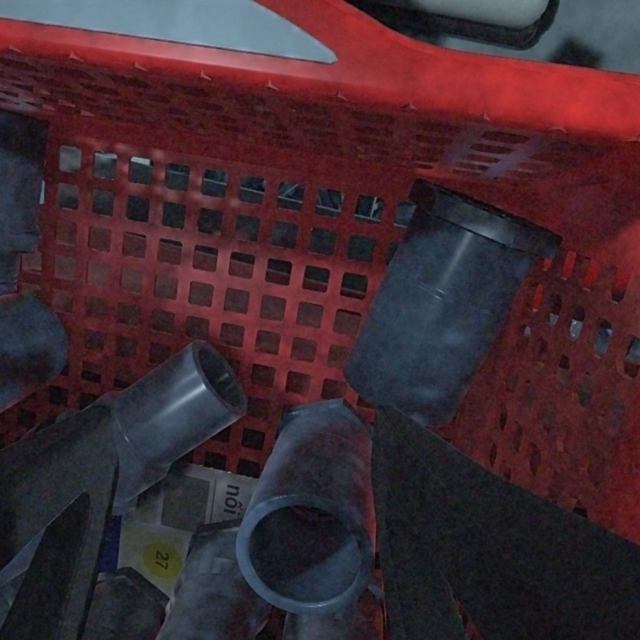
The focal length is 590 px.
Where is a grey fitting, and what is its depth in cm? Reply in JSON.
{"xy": [418, 372], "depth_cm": 14.8}
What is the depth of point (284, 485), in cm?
14.2
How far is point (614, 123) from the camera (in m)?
0.09
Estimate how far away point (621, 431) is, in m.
0.11
